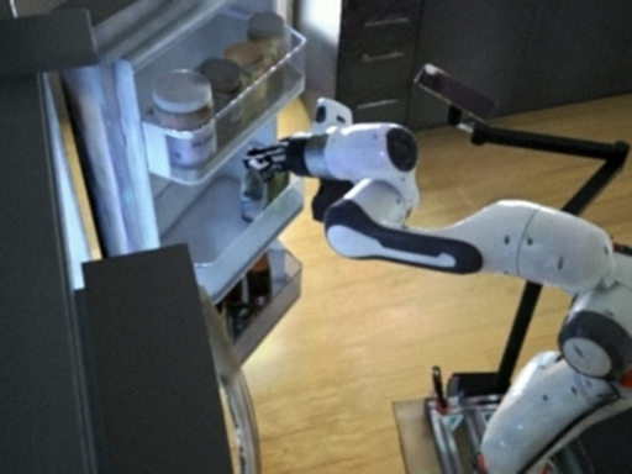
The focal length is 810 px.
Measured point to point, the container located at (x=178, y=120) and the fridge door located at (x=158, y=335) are 51.8 centimetres apart.
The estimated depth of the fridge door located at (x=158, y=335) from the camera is 73.8 centimetres.
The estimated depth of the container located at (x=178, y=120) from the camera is 118.3 centimetres.
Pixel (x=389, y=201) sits 126.9 centimetres from the camera.
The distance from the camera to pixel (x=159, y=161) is 124.2 centimetres.
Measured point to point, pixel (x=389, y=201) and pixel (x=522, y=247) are 22.8 centimetres apart.
